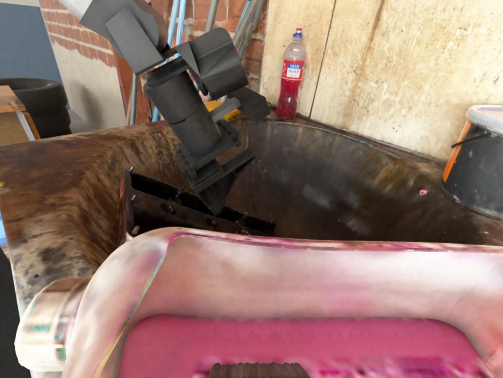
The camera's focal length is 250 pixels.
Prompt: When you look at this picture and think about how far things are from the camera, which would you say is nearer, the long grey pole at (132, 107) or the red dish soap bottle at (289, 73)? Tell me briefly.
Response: the red dish soap bottle

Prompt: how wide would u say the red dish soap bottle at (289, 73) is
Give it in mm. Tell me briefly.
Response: My estimate is 57 mm.

